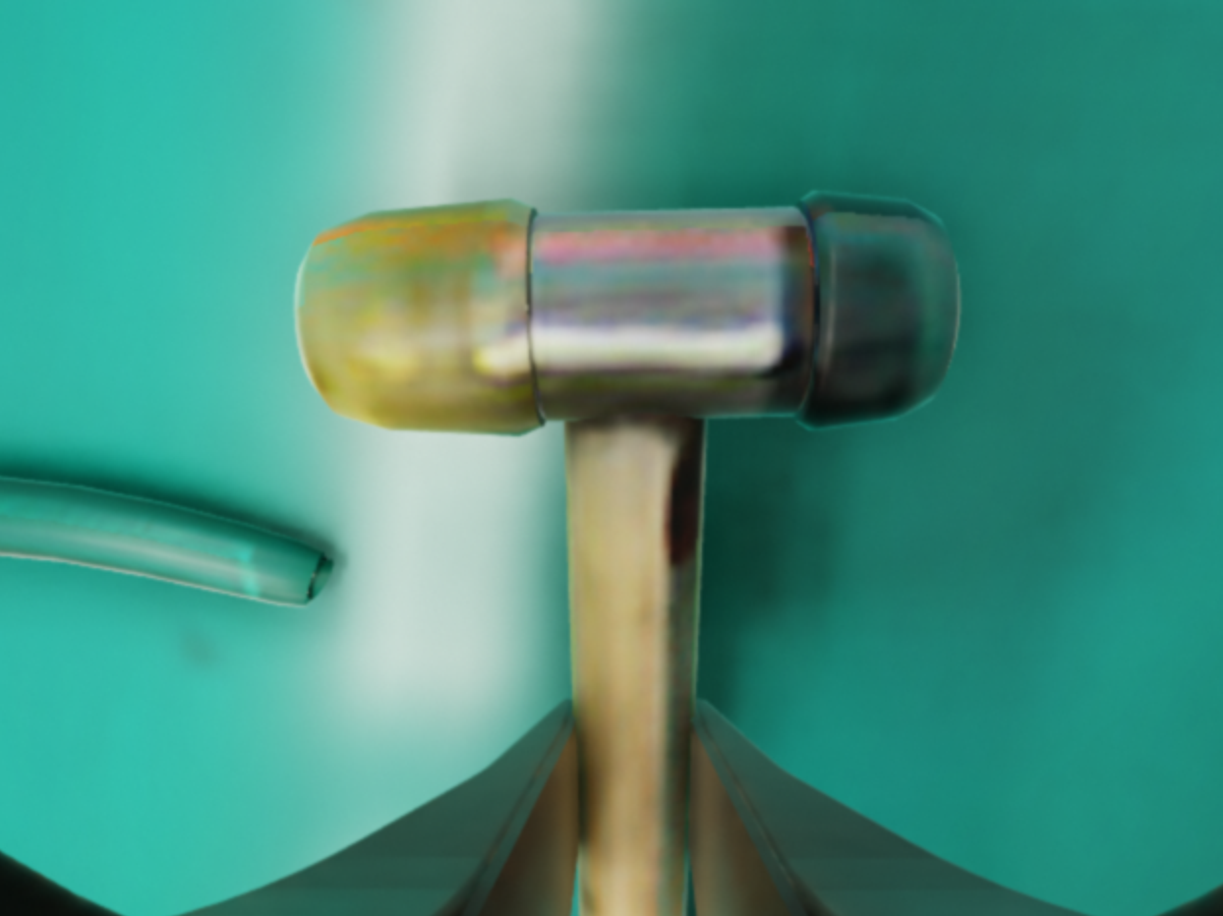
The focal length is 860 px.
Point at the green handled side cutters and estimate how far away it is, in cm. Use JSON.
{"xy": [52, 525], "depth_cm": 12.4}
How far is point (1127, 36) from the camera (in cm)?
11.6
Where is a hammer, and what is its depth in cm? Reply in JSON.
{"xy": [522, 335], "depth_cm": 8.2}
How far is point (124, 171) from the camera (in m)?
0.122
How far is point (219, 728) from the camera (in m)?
0.150
